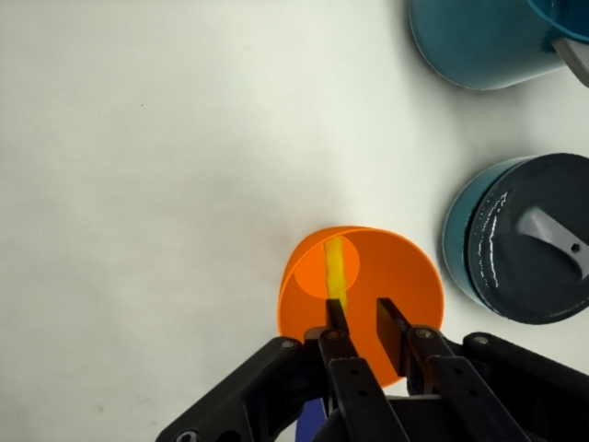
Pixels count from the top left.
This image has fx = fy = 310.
Question: how far ahead of the gripper tips is the spot at pixel (307, 215) along its axis
a: 5.4 cm
b: 3.5 cm
c: 8.4 cm
d: 2.2 cm
Answer: a

Question: The gripper should point straight at the spot at pixel (307, 215). How far must it move in each in-plane direction?
a: right 2.5 cm and up 4.8 cm
b: left 2.5 cm and down 4.8 cm
c: right 2.5 cm and down 4.8 cm
d: left 2.5 cm and up 4.8 cm
Answer: d

Question: The spot at pixel (128, 54): still ahead of the fingertips after they advance 10 cm in the direction they face?
a: Yes
b: No
Answer: b

Question: Is the spot at pixel (362, 98) located on the left relative to the gripper in this image?
a: No
b: Yes
Answer: a

Question: Shift the hand to face the spot at pixel (128, 54): how much over and up or down?
a: left 13.5 cm and down 14.8 cm
b: right 13.5 cm and up 14.8 cm
c: left 13.5 cm and up 14.8 cm
d: right 13.5 cm and down 14.8 cm
Answer: c

Question: if the hand moves 3 cm straight ahead, does it still fall short of the spot at pixel (362, 98)
a: No
b: Yes
Answer: b

